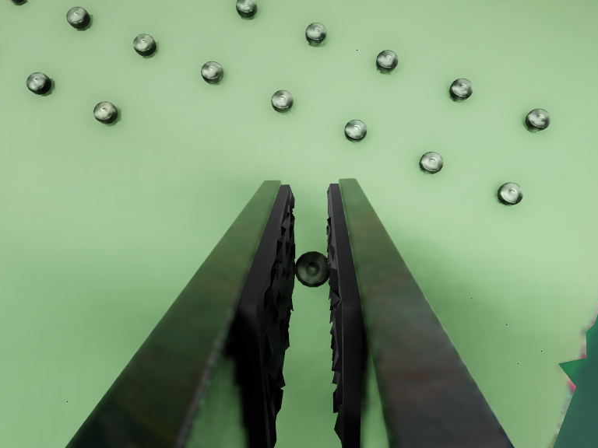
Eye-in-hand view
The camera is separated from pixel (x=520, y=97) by 15.2cm.
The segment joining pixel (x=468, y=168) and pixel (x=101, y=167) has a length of 14.2cm.
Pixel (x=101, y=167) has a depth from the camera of 15.9cm.
